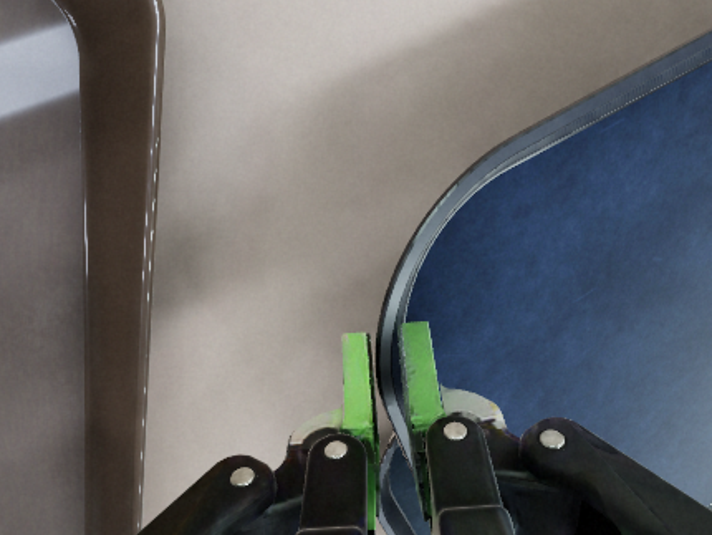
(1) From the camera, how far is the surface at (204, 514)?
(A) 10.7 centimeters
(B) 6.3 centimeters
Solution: (A) 10.7 centimeters
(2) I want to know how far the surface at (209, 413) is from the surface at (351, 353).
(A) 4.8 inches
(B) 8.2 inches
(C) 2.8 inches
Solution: (A) 4.8 inches
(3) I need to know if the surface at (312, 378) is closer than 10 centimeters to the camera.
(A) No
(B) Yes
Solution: (A) No
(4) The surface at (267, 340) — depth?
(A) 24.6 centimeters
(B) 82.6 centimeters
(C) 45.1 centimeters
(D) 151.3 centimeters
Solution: (A) 24.6 centimeters
